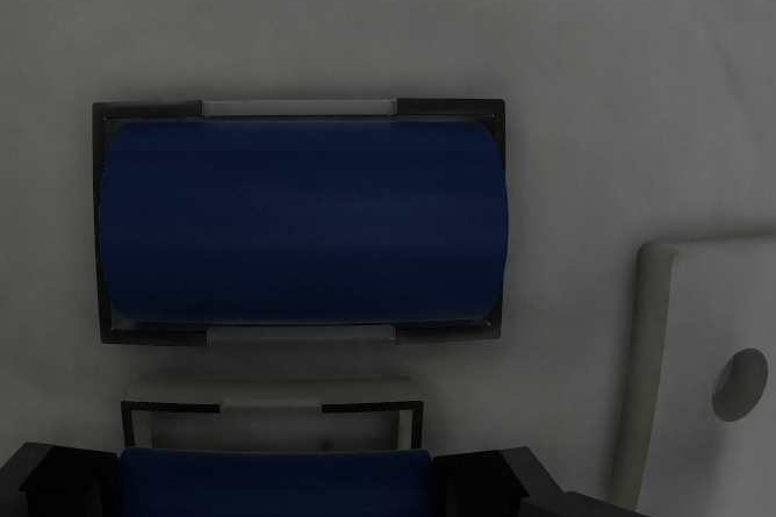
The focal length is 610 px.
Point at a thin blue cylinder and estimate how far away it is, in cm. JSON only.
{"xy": [300, 493], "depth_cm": 8.3}
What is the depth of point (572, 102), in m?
0.115
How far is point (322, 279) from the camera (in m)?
0.084
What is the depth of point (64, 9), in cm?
11.3
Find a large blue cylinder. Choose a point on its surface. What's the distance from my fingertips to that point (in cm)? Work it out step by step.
Where the fingertips would meet: at (275, 493), depth ≈ 8.7 cm
Large blue cylinder: at (185, 206), depth ≈ 8.3 cm
Forward = object depth - fingertip depth = 8.3 - 8.7 = -0.4 cm
Right of the fingertips ≈ -1.2 cm
Down from the fingertips ≈ -4.6 cm
Straight-line distance = √(forward² + right² + down²) = √((-0.4)² + (-1.2)² + (-4.6)²) = 4.8 cm
